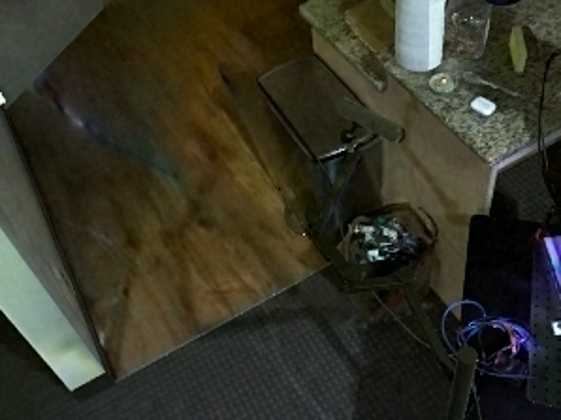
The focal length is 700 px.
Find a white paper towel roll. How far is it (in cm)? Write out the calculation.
Pixel: (413, 0)
Edge pixels: (395, 14), (444, 17)
Size in pixels = √((444 - 395)² + (17 - 14)²) = 49 px
Real size ≈ 12.6 cm
Depth = focal length × real size / size in pixels = 700 × 12.6 / 49 = 180.0 cm
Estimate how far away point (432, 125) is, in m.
1.991
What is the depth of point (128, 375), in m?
2.561
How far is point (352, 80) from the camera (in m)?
2.359
